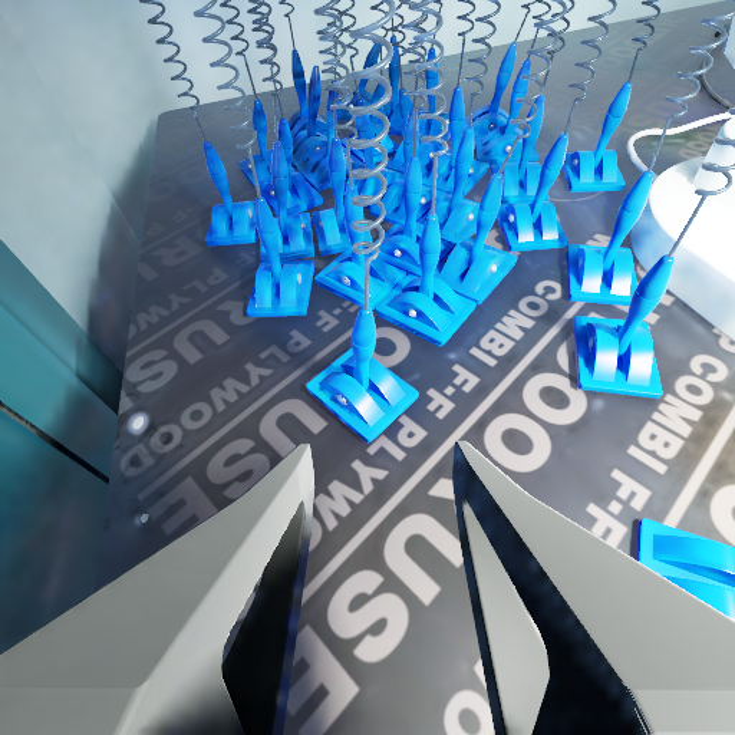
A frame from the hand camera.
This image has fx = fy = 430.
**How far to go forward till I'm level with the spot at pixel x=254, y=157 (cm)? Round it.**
about 28cm

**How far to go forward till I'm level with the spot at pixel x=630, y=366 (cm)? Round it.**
about 8cm

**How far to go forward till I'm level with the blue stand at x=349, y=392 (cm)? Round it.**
about 7cm

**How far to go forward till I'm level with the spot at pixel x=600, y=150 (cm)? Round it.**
about 24cm

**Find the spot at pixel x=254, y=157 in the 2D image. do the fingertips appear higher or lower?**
lower

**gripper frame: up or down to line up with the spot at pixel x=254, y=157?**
up

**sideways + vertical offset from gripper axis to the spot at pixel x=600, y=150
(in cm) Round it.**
15cm right; 6cm up

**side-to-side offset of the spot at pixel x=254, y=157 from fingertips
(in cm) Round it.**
10cm left

